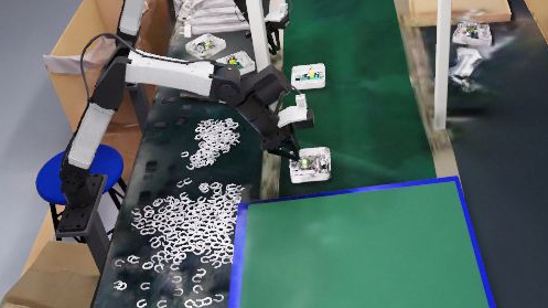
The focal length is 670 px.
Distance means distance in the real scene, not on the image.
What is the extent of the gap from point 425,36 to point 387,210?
78.6 cm

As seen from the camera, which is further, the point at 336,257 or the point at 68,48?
the point at 68,48

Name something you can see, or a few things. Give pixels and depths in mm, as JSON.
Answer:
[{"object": "green board", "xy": [406, 237], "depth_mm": 1420}, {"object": "white housing", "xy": [210, 43], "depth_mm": 2160}]

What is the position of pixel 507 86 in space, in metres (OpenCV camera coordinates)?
(0.631, -0.182, 1.819)

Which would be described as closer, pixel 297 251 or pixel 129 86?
pixel 297 251

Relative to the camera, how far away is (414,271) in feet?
4.425

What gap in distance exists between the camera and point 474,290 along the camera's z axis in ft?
4.243

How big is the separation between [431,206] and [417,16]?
2.888 feet

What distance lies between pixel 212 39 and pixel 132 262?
967mm

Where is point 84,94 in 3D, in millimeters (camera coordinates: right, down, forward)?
(-712, -224, 2492)

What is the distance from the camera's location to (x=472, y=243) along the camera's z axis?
1387 mm

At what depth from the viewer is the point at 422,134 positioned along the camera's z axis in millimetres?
1712

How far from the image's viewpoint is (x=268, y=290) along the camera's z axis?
135.5 centimetres

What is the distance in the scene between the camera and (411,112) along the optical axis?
5.870ft

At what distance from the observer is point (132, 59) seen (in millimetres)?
1384

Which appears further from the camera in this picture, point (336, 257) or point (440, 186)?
point (440, 186)

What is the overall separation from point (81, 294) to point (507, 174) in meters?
1.311

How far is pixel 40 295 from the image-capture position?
2063 mm
